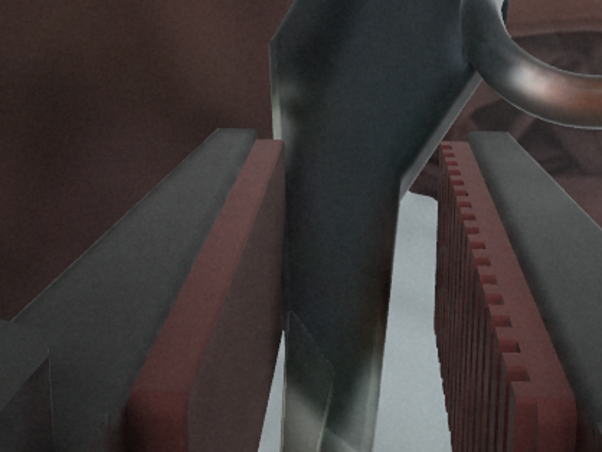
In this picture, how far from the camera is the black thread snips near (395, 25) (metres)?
0.145

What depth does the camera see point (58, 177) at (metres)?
0.275

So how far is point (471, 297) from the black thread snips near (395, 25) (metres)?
0.068

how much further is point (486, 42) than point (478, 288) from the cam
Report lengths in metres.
0.055

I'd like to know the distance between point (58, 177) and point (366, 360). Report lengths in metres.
0.173

